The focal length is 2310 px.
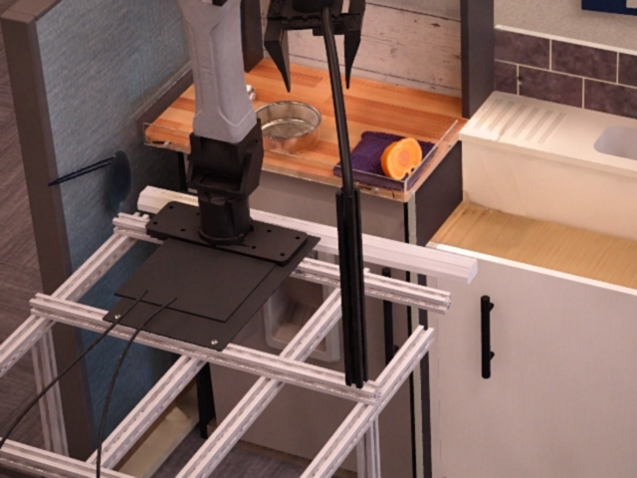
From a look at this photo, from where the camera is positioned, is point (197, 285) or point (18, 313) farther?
point (18, 313)

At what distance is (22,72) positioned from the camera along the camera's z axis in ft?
9.631

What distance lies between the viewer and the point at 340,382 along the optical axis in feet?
8.580

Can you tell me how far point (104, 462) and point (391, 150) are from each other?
0.625 meters

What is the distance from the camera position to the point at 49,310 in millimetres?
2774

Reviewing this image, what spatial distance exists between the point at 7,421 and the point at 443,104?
853 mm

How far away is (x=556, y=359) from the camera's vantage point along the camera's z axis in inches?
120.38

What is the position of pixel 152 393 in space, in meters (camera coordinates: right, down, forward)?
(-0.190, 0.177, 2.649)

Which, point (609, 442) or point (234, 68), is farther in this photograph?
point (609, 442)

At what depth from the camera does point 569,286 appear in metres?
2.983

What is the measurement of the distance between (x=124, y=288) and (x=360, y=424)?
375 millimetres

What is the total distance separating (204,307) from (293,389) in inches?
21.22

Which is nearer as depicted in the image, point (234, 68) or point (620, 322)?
point (234, 68)

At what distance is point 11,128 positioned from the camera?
4199mm

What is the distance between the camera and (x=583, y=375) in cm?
305.0

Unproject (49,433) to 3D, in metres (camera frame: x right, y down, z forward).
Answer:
(-0.336, 0.243, 2.884)

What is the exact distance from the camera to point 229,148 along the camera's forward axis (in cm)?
278.1
